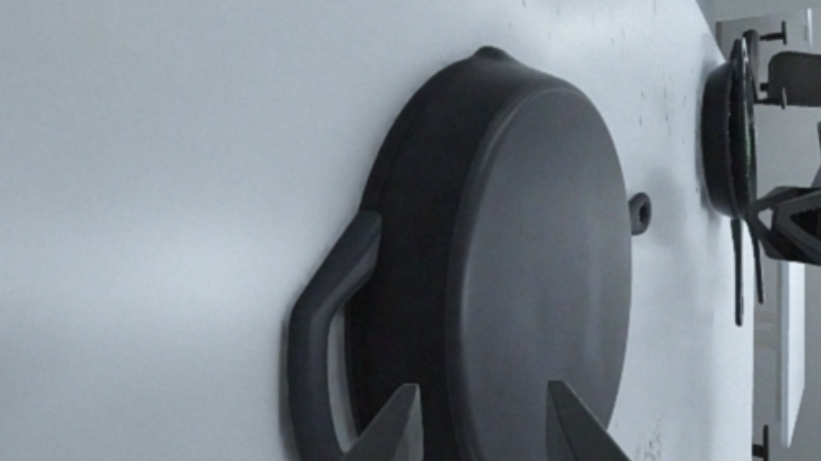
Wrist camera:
Operator: left/right distance from the fingertips to the spot at (577, 195)
[cm] Roughly is fine. Just the number. Count right as positive.
Robot: 5
Operator: left/right distance from the fingertips to the spot at (572, 381)
[cm] Roughly is fine. Just the number. Positive means right.
Robot: 4
Operator: Could you estimate how far the spot at (473, 144) is from the camera (cm)? Roughly is fine. Just the number.
Robot: 21
Operator: The spot at (572, 381): how far in front of the fingers, along the direction the hand points (cm)? Roughly is fine. Just the number.
Robot: 13
